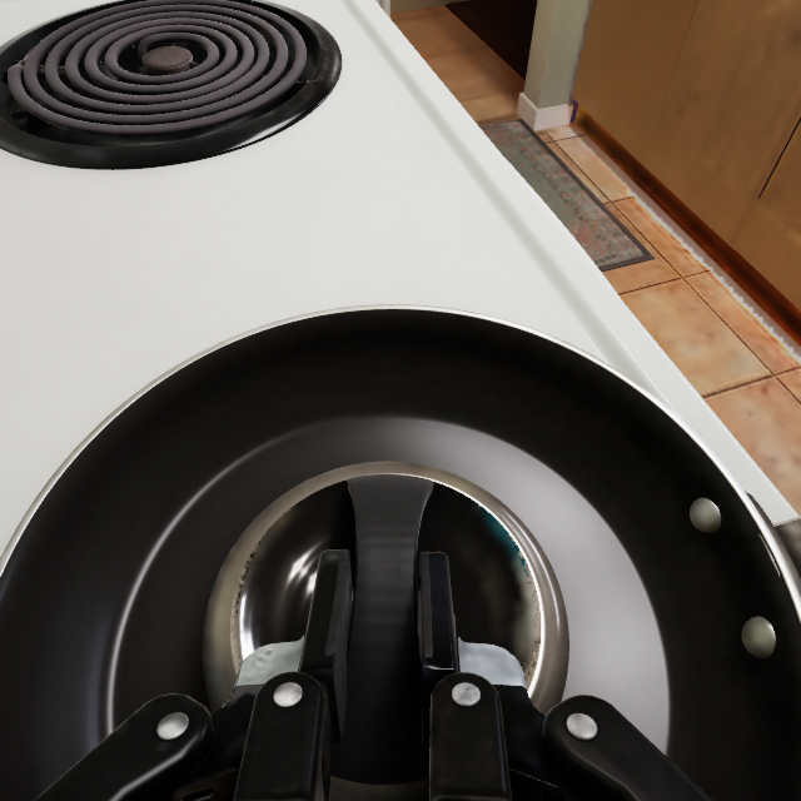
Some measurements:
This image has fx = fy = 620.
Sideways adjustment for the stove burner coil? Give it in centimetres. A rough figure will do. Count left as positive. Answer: +14
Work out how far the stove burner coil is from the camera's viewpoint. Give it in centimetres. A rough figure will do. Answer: 39
